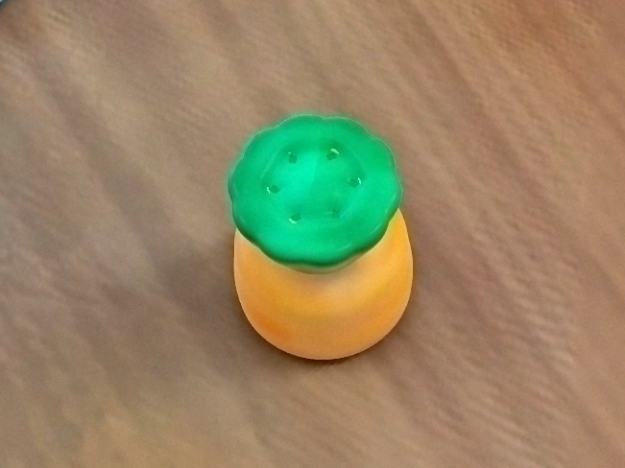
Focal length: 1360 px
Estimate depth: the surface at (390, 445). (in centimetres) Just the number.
26.8
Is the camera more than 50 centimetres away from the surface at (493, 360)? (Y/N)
N
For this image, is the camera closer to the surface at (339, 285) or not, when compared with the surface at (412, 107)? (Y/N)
Y
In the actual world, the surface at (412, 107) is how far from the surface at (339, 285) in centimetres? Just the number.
6.4
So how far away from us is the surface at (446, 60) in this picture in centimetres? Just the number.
31.3
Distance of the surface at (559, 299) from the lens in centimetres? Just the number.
28.2
